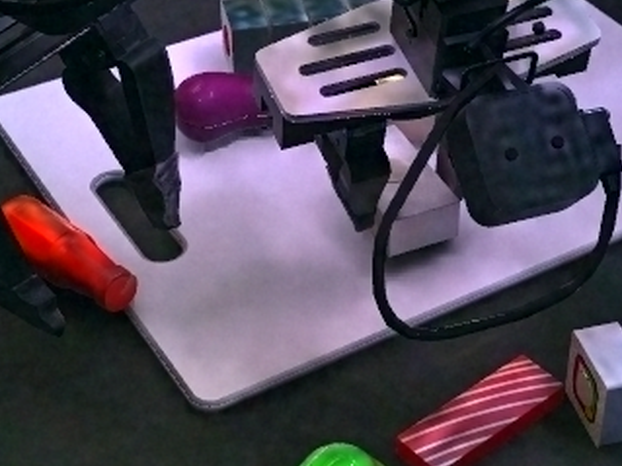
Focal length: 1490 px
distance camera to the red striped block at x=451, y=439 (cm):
62.7
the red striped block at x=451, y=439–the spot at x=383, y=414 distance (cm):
4.0
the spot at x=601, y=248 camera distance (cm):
57.9
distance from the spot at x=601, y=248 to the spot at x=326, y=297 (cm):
16.6
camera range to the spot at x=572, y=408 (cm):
65.6
